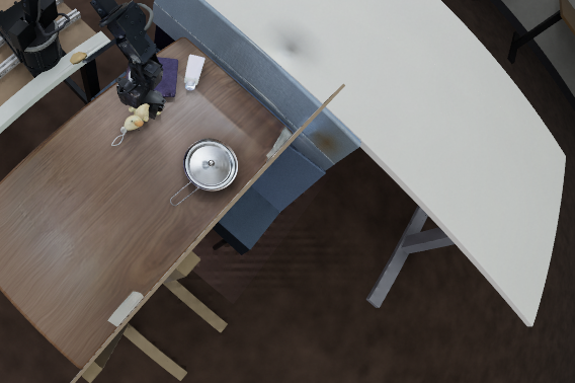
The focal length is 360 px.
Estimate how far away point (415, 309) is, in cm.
158.6
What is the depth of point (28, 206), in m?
0.545
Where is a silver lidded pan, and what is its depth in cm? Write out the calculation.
Location: (218, 160)
Endpoints: (185, 165), (234, 165)
Span in pixels = 234 - 185 = 49 px
Physical span ≈ 9.8 cm
Depth = focal length × physical span / span in pixels = 360 × 9.8 / 49 = 72.0 cm
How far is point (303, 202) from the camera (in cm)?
152.3
